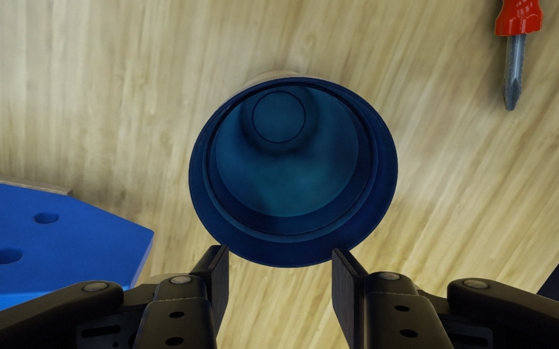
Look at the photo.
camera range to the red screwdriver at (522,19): 21.4 cm.
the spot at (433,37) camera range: 23.8 cm.
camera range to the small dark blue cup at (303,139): 24.1 cm.
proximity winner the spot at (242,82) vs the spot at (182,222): The spot at (242,82).
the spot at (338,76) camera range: 24.5 cm.
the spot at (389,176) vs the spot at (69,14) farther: The spot at (69,14).
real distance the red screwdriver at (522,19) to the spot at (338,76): 11.3 cm.
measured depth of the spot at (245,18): 22.6 cm.
